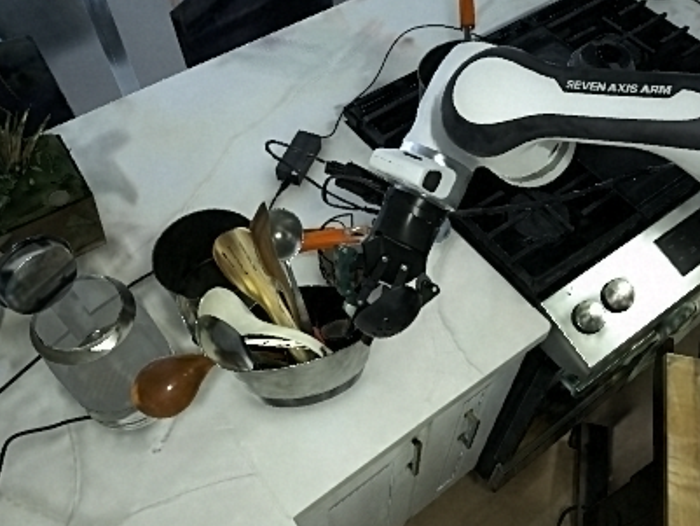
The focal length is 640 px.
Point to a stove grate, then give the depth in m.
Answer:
(493,249), 1.083 m

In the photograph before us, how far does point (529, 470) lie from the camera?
5.834 ft

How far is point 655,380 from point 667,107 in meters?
0.89

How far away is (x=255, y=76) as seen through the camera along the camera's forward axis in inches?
54.67

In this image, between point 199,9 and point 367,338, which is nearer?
point 367,338

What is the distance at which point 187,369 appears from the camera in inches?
30.97

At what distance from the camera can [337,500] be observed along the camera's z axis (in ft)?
3.25

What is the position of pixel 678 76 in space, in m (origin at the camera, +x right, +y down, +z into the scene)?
(0.266, -0.151, 0.513)

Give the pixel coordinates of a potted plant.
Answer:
(41, 198)

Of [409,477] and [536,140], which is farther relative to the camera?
[409,477]

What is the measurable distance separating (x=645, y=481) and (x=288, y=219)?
2.964 feet

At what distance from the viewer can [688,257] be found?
109.4 cm

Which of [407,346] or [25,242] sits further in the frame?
[407,346]

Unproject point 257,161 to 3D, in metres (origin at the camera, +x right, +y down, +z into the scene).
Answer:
(-0.178, -0.195, 1.244)

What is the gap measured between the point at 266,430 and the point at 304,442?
0.06 m

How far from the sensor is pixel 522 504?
1726 mm

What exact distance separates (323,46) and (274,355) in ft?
2.58

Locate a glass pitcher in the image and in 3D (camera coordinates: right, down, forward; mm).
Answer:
(95, 355), at (-310, 113, 782)

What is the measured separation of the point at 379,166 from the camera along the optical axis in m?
0.66

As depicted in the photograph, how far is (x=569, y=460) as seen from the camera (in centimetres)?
179.1
